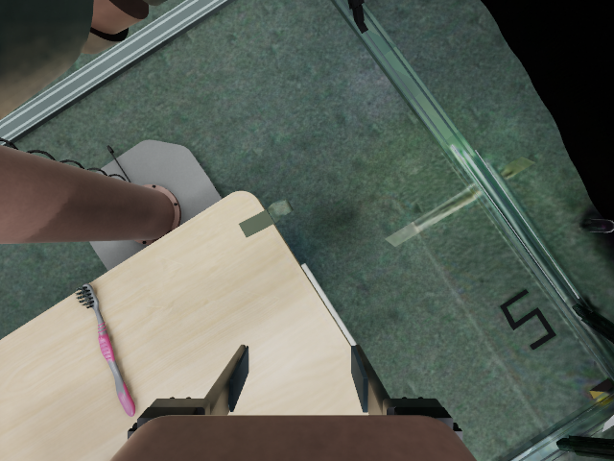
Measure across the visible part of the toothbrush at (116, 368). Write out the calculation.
Actual size ~ 17.6 cm
Opposite edges: (82, 287), (135, 413)
Size in the image = sqrt((135 - 82)**2 + (413 - 287)**2) = 137 px
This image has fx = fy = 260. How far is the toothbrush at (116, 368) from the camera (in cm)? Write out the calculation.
Distance from the camera = focal length * actual size / size in the image = 260 * 17.6 / 137 = 33.4 cm
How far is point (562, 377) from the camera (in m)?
0.907
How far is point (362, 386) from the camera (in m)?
0.158
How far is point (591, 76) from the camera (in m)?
0.759
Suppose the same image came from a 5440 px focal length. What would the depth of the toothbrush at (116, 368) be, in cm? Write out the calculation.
Distance from the camera = focal length * actual size / size in the image = 5440 * 17.6 / 137 = 698.9 cm
